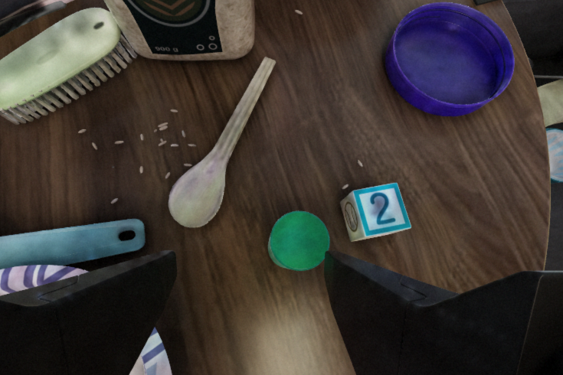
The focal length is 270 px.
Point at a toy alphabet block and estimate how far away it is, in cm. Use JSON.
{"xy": [377, 209], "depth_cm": 16.5}
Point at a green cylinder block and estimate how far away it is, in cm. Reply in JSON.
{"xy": [305, 243], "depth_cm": 13.0}
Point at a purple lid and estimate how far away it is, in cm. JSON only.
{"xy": [421, 68], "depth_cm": 22.1}
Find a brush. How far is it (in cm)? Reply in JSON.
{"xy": [23, 85], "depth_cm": 18.7}
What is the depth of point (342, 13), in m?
0.234
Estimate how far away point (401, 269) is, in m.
0.187
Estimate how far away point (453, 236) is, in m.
0.193
